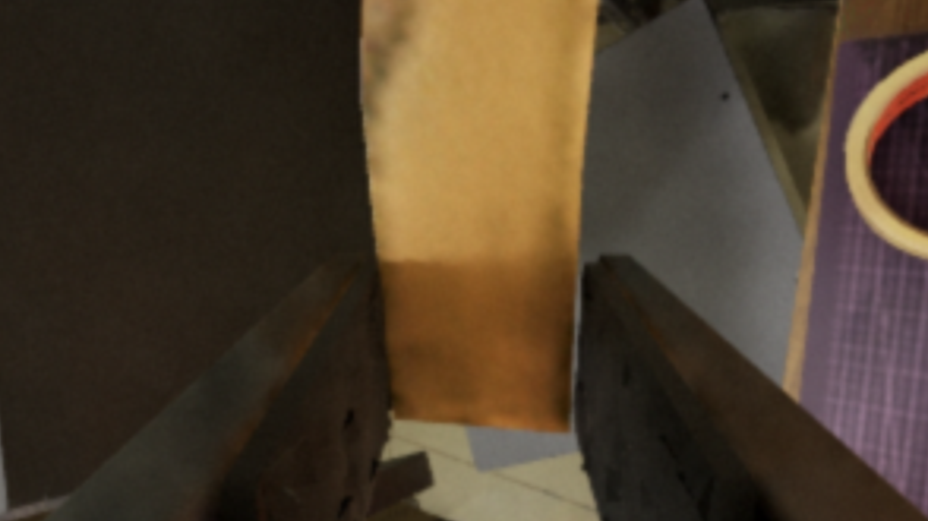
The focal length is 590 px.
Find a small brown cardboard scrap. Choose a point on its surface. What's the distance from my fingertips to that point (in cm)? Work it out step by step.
Where the fingertips would meet: pixel (482, 350), depth ≈ 7.7 cm
Small brown cardboard scrap: pixel (462, 282), depth ≈ 7.1 cm
Forward = object depth − fingertip depth = 7.1 − 7.7 = -0.6 cm
Right of the fingertips ≈ -0.2 cm
Down from the fingertips ≈ -0.9 cm
Total distance = √(forward² + right² + down²) = √((-0.6)² + (-0.2)² + (-0.9)²) = 1.1 cm
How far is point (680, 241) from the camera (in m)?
0.790
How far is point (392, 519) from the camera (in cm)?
134.7
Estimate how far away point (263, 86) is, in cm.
25.9
